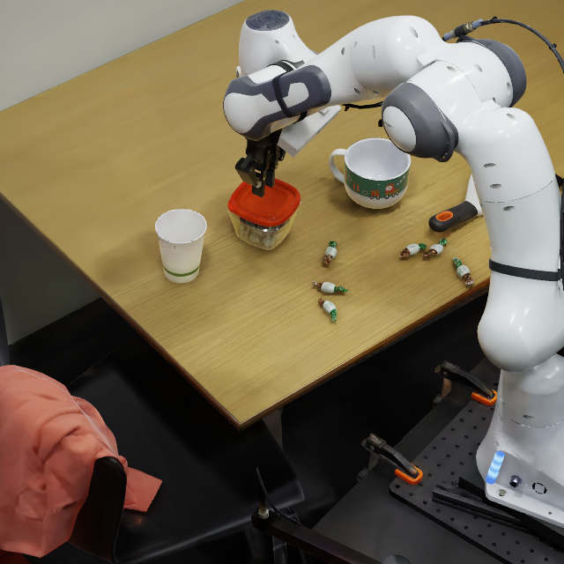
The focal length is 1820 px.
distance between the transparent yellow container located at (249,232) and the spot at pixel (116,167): 0.33 metres
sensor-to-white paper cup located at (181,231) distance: 3.17 metres
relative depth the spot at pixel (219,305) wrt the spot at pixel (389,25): 0.60 metres
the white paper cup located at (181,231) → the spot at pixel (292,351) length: 0.30 metres
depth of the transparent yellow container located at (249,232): 3.20 metres
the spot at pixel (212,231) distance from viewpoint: 3.26 metres
